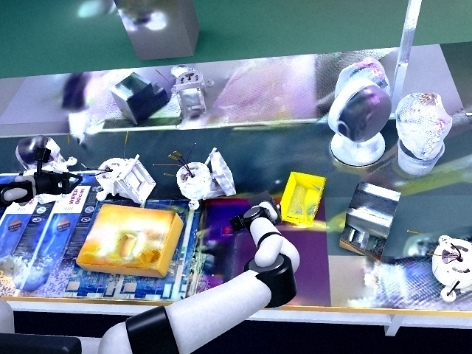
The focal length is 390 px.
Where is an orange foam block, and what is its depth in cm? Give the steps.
Position in the image: (152, 238)
Edges: (87, 236), (176, 246)
Span in pixels = √((176 - 87)² + (246 - 236)²) = 90 px
Physical span ≈ 30.6 cm
Depth = focal length · physical span / span in pixels = 390 · 30.6 / 90 = 132.6 cm
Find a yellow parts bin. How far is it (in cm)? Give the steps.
Position in the image: (313, 184)
Edges: (284, 193), (319, 203)
Span in pixels = √((319 - 284)² + (203 - 193)²) = 36 px
Physical span ≈ 11.8 cm
Depth = focal length · physical span / span in pixels = 390 · 11.8 / 36 = 127.8 cm
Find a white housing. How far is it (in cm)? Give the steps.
Position in the image: (190, 189)
Edges: (180, 190), (229, 168)
Span in pixels = √((229 - 180)² + (190 - 168)²) = 54 px
Physical span ≈ 20.1 cm
Depth = focal length · physical span / span in pixels = 390 · 20.1 / 54 = 145.2 cm
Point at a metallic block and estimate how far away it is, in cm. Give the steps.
Position in the image: (362, 222)
Edges: (358, 252), (379, 186)
Span in pixels = √((379 - 358)² + (252 - 186)²) = 69 px
Physical span ≈ 21.2 cm
Depth = focal length · physical span / span in pixels = 390 · 21.2 / 69 = 119.8 cm
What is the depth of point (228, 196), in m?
1.423
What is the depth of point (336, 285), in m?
1.160
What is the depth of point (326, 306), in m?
1.128
